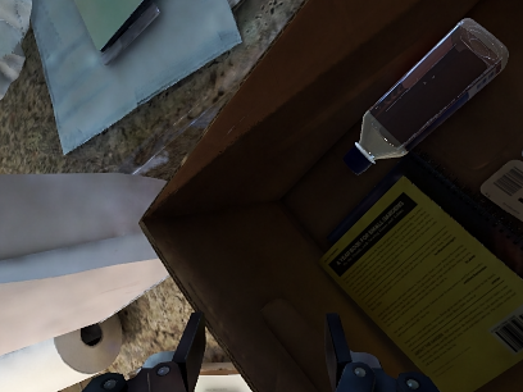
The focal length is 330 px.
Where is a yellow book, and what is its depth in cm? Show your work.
Position in the image: (422, 263)
Edges: (395, 343), (489, 249)
Apparent size = sqrt((489 - 395)^2 + (343 - 249)^2) = 133 px
Physical size ≈ 13.9 cm
Distance = focal length * physical size / apparent size = 330 * 13.9 / 133 = 34.5 cm
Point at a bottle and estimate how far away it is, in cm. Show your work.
Position in the image: (458, 78)
Edges: (400, 79), (441, 122)
Apparent size = sqrt((441 - 400)^2 + (122 - 79)^2) = 59 px
Physical size ≈ 6.1 cm
Distance = focal length * physical size / apparent size = 330 * 6.1 / 59 = 34.1 cm
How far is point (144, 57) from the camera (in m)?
0.402
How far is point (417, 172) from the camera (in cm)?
37.7
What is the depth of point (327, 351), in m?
0.158
